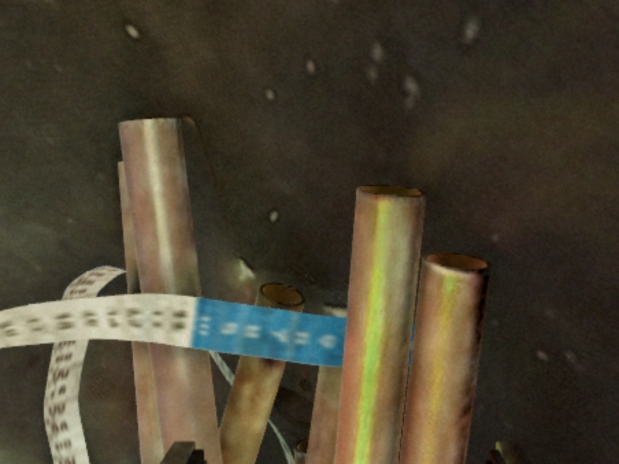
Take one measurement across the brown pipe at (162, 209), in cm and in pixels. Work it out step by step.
Actual size ≈ 1.9 cm
Edges: (130, 213), (190, 206)
Size in the image = √((190 - 130)² + (213 - 206)²) = 60 px
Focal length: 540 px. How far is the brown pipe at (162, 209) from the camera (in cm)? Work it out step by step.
Distance from the camera = focal length · actual size / size in the image = 540 · 1.9 / 60 = 17.1 cm
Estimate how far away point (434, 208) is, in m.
0.161
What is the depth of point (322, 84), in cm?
14.3
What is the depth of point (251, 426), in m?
0.232
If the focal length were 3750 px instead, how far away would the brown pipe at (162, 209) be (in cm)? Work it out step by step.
Distance from the camera = focal length · actual size / size in the image = 3750 · 1.9 / 60 = 118.8 cm
